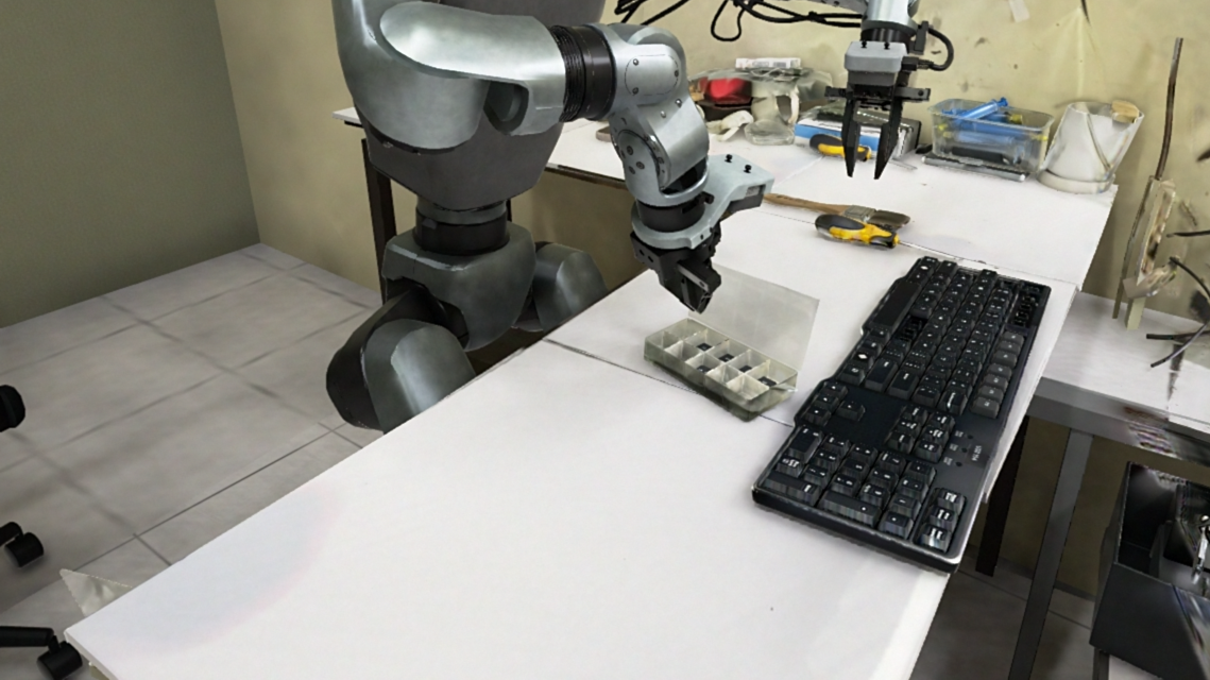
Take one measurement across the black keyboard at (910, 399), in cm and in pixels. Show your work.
True size ≈ 13.4 cm
Edge pixels: (834, 373), (1003, 431)
Apparent size = √((1003 - 834)² + (431 - 373)²) = 179 px
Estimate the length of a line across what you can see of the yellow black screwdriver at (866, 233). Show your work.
True size ≈ 16.3 cm
Edge pixels: (814, 221), (959, 257)
Apparent size = √((959 - 814)² + (257 - 221)²) = 149 px
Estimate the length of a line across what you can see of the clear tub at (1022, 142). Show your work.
True size ≈ 15.5 cm
Edge pixels: (931, 123), (1046, 144)
Apparent size = √((1046 - 931)² + (144 - 123)²) = 117 px
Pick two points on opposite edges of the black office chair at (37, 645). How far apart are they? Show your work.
True size ≈ 11.0 cm
Edge pixels: (8, 625), (74, 671)
Apparent size = √((74 - 8)² + (671 - 625)²) = 80 px
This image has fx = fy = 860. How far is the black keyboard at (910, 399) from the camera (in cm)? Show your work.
Distance from the camera = focal length × true size / apparent size = 860 × 13.4 / 179 = 64.4 cm
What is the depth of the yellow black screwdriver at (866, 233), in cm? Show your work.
Distance from the camera = focal length × true size / apparent size = 860 × 16.3 / 149 = 94.1 cm
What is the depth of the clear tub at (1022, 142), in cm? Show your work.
Distance from the camera = focal length × true size / apparent size = 860 × 15.5 / 117 = 113.9 cm
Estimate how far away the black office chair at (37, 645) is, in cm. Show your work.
Distance from the camera = focal length × true size / apparent size = 860 × 11.0 / 80 = 118.2 cm
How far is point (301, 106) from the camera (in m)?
2.316
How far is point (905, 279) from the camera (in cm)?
86.2
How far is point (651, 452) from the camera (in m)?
0.621
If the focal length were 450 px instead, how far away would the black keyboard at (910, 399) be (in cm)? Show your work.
Distance from the camera = focal length × true size / apparent size = 450 × 13.4 / 179 = 33.7 cm
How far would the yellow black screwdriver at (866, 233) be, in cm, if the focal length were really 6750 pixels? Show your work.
Distance from the camera = focal length × true size / apparent size = 6750 × 16.3 / 149 = 738.4 cm
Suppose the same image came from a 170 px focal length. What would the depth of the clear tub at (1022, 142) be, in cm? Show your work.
Distance from the camera = focal length × true size / apparent size = 170 × 15.5 / 117 = 22.5 cm
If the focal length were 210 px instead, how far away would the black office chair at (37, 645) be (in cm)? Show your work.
Distance from the camera = focal length × true size / apparent size = 210 × 11.0 / 80 = 28.9 cm
